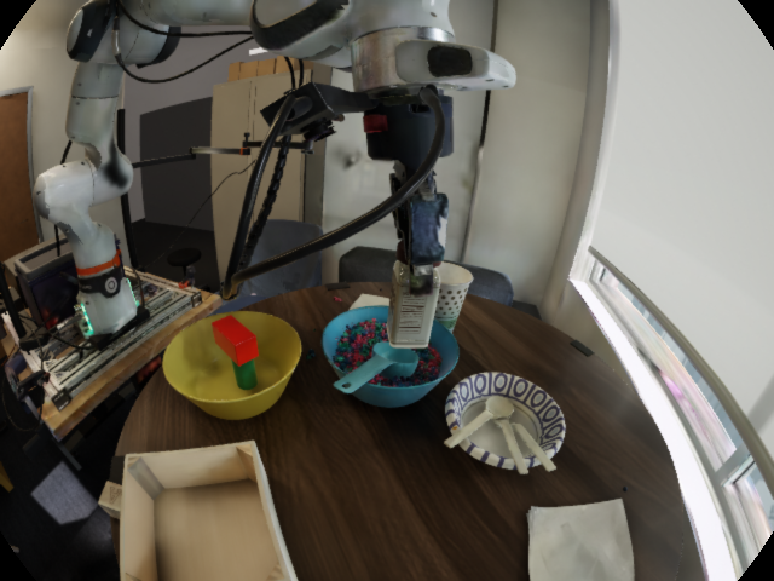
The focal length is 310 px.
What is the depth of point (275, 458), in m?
0.29
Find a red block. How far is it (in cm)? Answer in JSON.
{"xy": [244, 347], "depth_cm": 31.5}
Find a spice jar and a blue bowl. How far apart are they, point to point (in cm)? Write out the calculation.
Spice jar: at (410, 318), depth: about 30.9 cm
Blue bowl: at (381, 398), depth: about 34.1 cm
Difference in the image plane: about 9.9 cm
Depth difference = 34.1 - 30.9 = 3.2 cm
Straight-line distance = sqrt(difference in the image plane^2 + depth difference^2) = sqrt(9.9^2 + 3.2^2) = 10.4 cm
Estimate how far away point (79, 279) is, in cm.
45.0
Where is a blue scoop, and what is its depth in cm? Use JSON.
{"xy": [382, 351], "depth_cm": 41.5}
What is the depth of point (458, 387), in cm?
36.2
